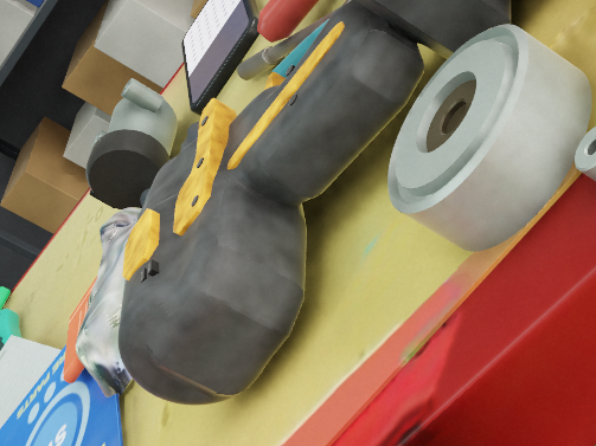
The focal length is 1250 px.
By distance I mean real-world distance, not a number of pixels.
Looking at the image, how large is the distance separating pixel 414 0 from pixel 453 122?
0.06 meters

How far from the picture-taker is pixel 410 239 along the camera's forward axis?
0.47m

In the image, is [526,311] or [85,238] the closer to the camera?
[526,311]

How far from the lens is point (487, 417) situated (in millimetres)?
400

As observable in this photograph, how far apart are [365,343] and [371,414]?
0.114 feet

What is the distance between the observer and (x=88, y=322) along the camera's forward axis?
68.1 centimetres

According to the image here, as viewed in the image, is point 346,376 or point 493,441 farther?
point 346,376

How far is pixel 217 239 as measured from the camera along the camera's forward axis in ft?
1.66

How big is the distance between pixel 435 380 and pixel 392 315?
1.96 inches

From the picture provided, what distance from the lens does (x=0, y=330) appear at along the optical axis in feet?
3.29

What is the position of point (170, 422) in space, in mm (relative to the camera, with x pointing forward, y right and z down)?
(601, -61, 96)

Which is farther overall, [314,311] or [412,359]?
[314,311]

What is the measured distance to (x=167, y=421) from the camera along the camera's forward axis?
23.80 inches

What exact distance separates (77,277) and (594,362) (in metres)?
0.60

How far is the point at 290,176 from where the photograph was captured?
52.0cm

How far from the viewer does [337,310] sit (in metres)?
0.50

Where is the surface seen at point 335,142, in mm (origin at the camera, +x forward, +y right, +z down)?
(507, 15, -33)
